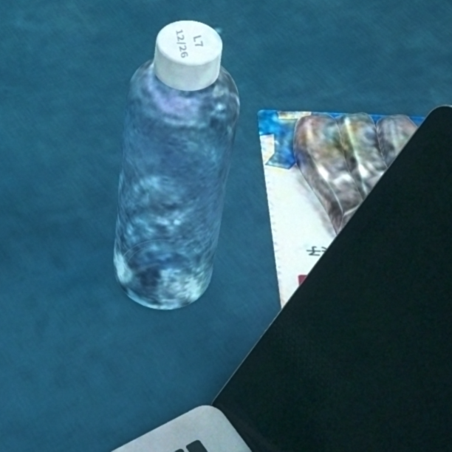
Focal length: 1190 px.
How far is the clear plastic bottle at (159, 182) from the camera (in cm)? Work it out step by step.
Real size ~ 5.6 cm
Opposite edges: (118, 178), (225, 191)
Size in pixels = sqrt((225 - 118)**2 + (191 - 178)**2) = 108 px
Distance from the camera = focal length * real size / size in pixels = 1190 * 5.6 / 108 = 61.7 cm
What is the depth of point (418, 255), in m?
0.540
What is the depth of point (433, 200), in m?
0.535
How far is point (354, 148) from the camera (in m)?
0.750
